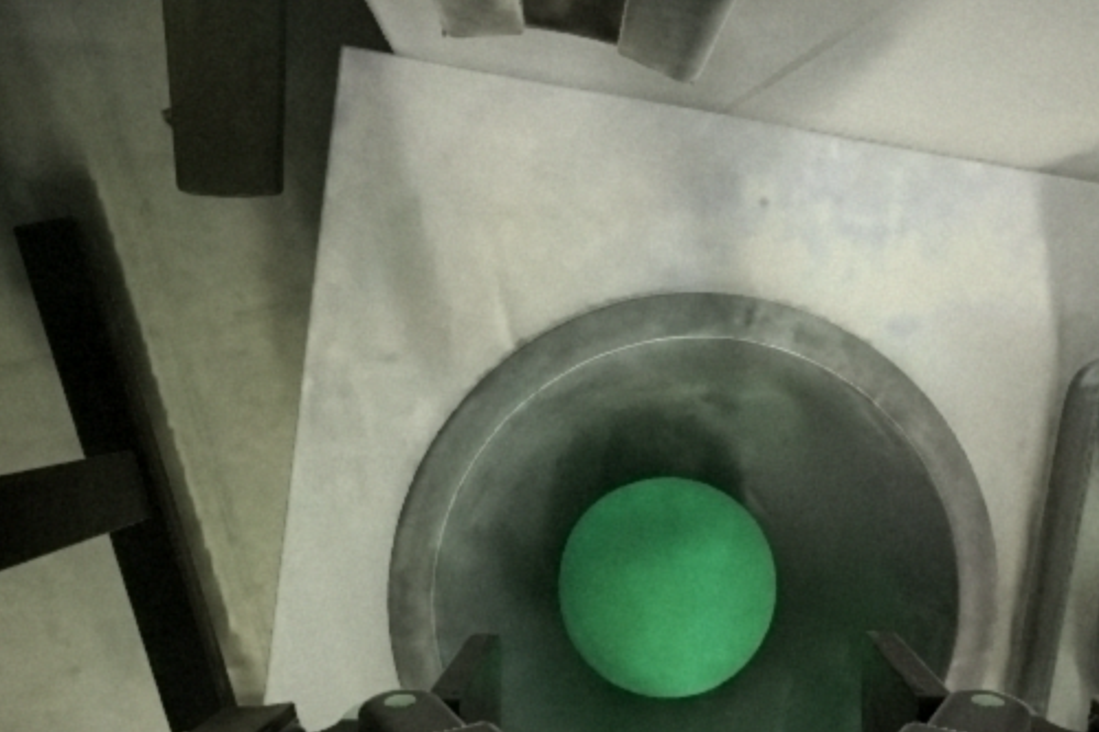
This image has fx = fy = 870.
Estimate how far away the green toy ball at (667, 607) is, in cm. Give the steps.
Real size ≈ 6.2 cm
Opposite edges: (667, 477), (667, 696)
Size in pixels = 696 - 477 = 219 px
Depth = focal length · real size / size in pixels = 870 · 6.2 / 219 = 24.6 cm
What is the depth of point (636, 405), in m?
0.27
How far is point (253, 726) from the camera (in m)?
0.12
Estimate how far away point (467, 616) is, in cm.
25.0
